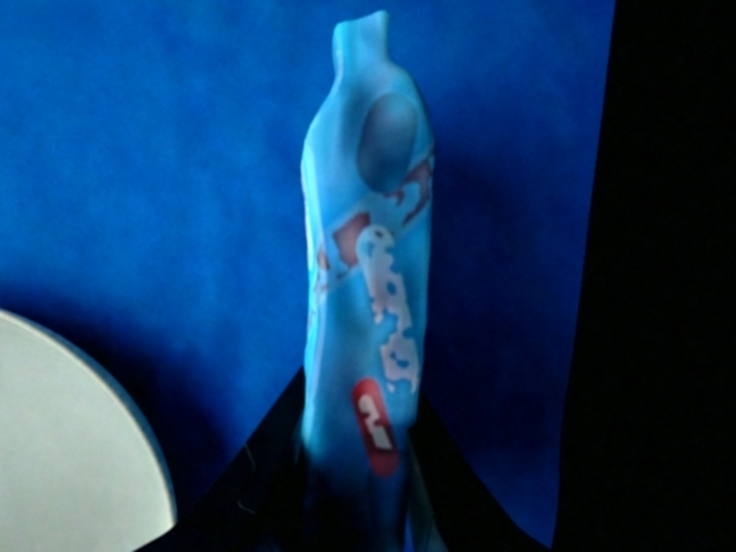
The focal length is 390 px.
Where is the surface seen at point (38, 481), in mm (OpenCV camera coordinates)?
(-156, 98, 184)

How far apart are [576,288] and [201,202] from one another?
0.559 ft

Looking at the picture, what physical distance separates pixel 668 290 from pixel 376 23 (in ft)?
0.577

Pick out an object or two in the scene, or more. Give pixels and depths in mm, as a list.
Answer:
- blue packet (357, 455): 99 mm

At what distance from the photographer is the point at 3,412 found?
17.9 centimetres

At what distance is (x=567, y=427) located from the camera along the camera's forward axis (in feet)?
0.612

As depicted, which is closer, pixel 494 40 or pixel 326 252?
pixel 326 252

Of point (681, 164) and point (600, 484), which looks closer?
point (681, 164)

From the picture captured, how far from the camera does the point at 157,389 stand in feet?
0.591

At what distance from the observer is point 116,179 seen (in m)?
0.167

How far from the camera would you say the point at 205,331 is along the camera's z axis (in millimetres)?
176

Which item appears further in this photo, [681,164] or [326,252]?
[681,164]

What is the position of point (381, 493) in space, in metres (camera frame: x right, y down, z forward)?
(0.003, 0.056, 0.100)

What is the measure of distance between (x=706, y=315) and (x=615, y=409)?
6.0 cm

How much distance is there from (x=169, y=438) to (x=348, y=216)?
0.521 ft

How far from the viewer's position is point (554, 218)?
170mm

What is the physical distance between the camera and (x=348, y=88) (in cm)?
8.6

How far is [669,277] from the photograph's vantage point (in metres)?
0.177
